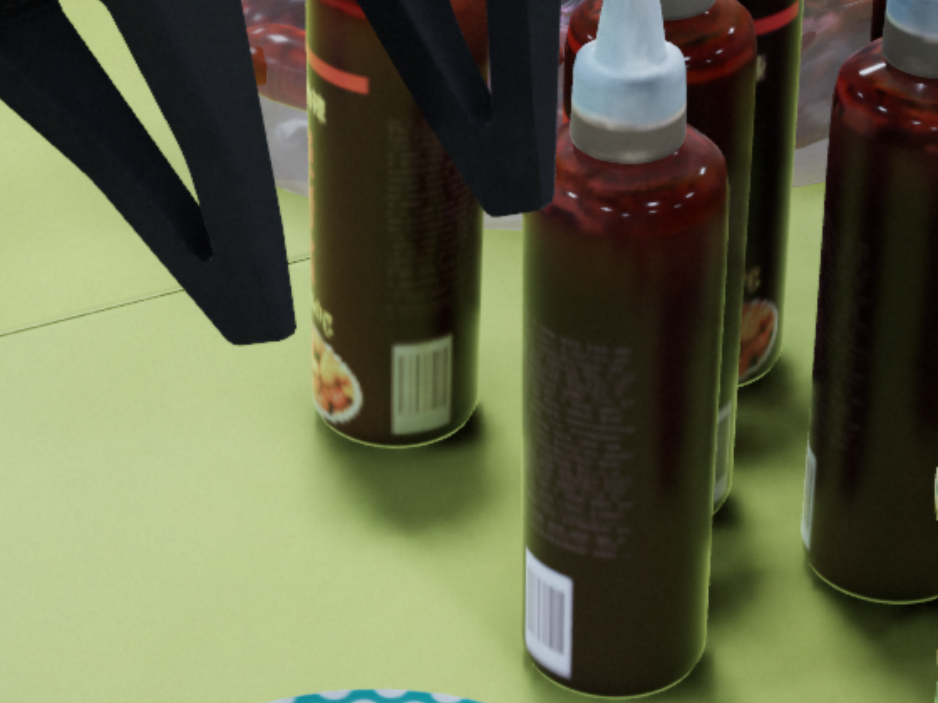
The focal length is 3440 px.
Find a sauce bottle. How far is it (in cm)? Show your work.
Location: (640, 578)
Edge pixels: (521, 409), (718, 411)
Apparent size = sqrt((718 - 521)^2 + (411 - 409)^2) = 197 px
Actual size: about 5.0 cm
Depth = focal length * actual size / apparent size = 3440 * 5.0 / 197 = 87.3 cm
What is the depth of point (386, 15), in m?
0.546
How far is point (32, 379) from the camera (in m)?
1.038
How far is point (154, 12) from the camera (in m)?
0.471
